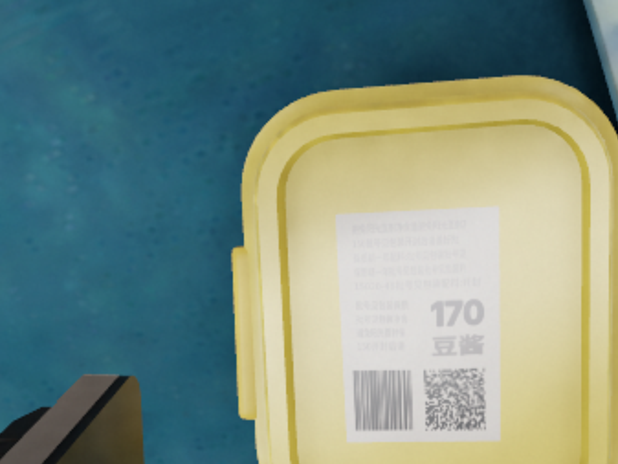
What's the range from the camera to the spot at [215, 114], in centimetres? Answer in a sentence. The estimated depth of the spot at [215, 114] from the camera is 24.9 centimetres.
